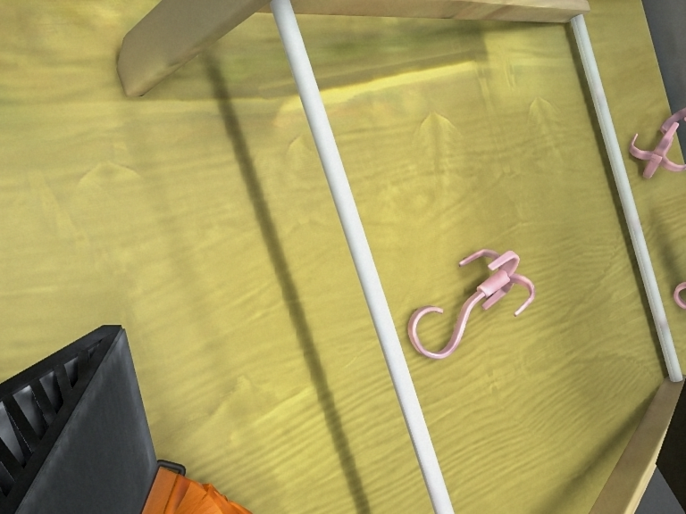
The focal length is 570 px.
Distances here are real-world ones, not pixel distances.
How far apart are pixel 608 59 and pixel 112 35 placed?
55.5cm

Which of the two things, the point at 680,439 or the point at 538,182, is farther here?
the point at 538,182

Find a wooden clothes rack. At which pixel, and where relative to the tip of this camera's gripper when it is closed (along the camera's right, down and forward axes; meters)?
(160, 29), offset (-0.113, -0.145, 0.230)

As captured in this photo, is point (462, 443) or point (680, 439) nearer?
point (680, 439)

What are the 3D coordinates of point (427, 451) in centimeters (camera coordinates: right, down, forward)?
(4.7, 10.9, 31.9)

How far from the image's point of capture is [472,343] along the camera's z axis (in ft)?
1.673

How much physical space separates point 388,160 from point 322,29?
0.117m

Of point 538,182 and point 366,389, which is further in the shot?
point 538,182

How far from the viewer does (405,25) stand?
50.5 cm

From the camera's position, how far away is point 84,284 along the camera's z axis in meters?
0.348

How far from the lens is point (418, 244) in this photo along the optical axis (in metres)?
0.489

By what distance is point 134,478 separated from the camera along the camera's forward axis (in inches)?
3.15

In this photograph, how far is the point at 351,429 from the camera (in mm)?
436

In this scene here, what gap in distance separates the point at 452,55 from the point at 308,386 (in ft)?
1.086

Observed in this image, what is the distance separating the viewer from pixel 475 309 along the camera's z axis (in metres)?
0.516

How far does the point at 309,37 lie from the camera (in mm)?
451

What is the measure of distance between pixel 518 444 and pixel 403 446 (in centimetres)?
13.4

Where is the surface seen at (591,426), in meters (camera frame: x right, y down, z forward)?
(0.256, 0.174, 0.586)

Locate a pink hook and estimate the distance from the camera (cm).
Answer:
(507, 275), 48.9 cm
